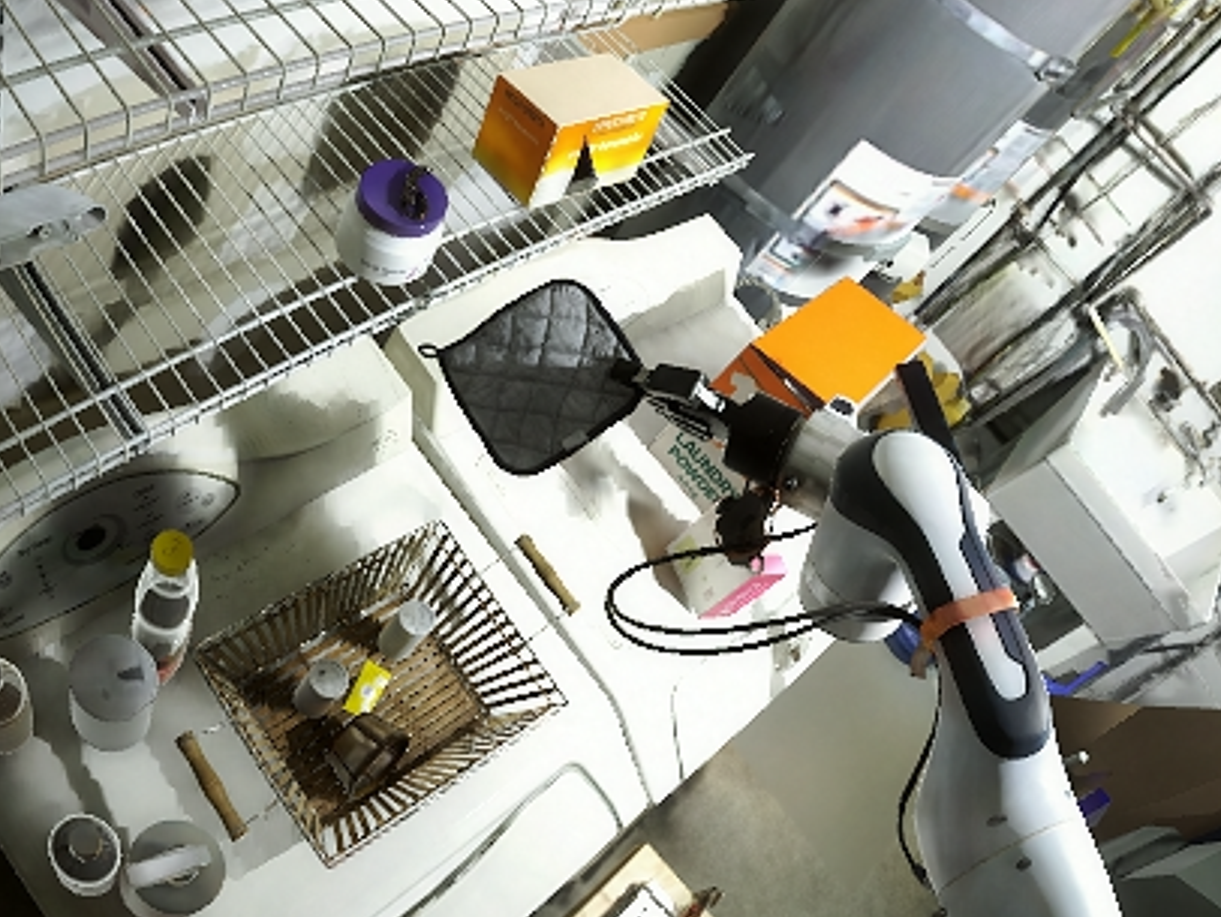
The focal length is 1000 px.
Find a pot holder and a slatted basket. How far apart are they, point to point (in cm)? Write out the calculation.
Pot holder: at (530, 404), depth ~ 90.8 cm
Slatted basket: at (434, 753), depth ~ 106.5 cm
Offset across the image ~ 39.8 cm
Depth offset = 106.5 - 90.8 = 15.7 cm
Distance = sqrt(offset across the image**2 + depth offset**2) = sqrt(39.8**2 + 15.7**2) = 42.8 cm
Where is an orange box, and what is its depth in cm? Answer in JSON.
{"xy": [536, 154], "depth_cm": 104.4}
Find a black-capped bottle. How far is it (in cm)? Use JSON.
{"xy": [4, 720], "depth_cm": 77.7}
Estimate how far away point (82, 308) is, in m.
1.12
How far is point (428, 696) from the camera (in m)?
1.10
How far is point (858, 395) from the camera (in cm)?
121.4
